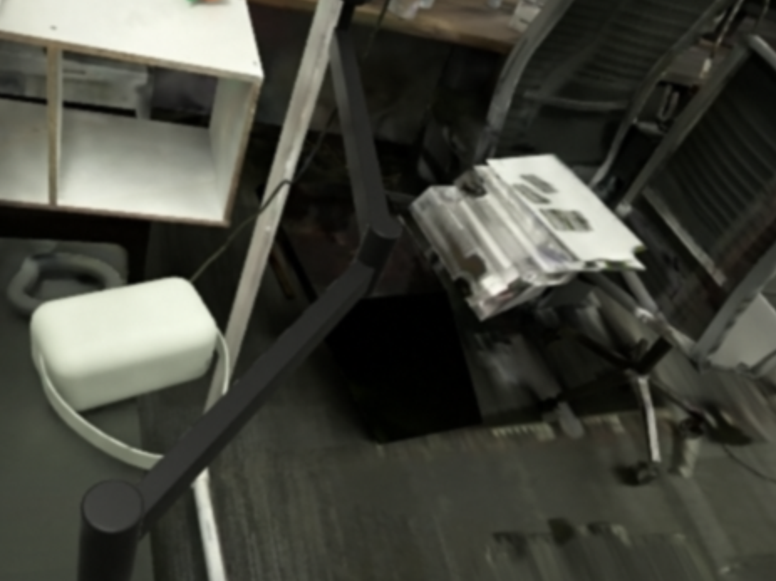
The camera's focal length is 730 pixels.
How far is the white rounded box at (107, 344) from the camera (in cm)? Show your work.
Real size ≈ 17.7 cm
Edges: (50, 401), (174, 278)
Size in the image = sqrt((174 - 50)^2 + (401 - 278)^2) = 175 px
Depth = focal length * real size / size in the image = 730 * 17.7 / 175 = 73.8 cm
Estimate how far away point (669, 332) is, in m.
1.724
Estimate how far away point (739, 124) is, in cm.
154.0
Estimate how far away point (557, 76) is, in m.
1.797
